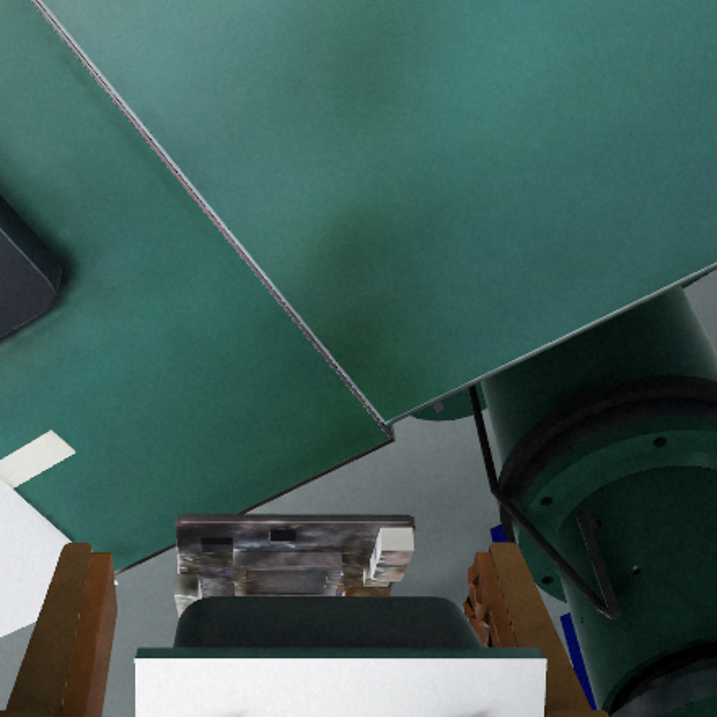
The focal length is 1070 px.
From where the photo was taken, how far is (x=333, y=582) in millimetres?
183

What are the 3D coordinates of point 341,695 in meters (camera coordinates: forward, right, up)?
(0.069, -0.001, -0.022)

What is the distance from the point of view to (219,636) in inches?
3.02

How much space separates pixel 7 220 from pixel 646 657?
1.013 ft

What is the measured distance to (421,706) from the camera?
70 mm

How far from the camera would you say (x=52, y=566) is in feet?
1.53

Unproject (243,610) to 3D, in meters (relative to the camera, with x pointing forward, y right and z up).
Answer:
(0.083, -0.009, -0.020)

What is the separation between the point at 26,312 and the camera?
14.21 inches

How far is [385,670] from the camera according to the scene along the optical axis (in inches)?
2.74

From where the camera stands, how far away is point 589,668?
491 mm

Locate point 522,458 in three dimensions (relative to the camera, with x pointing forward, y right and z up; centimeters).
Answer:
(55.1, 8.2, -5.1)

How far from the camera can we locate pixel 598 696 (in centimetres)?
47.6

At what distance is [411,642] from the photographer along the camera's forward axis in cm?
7.7
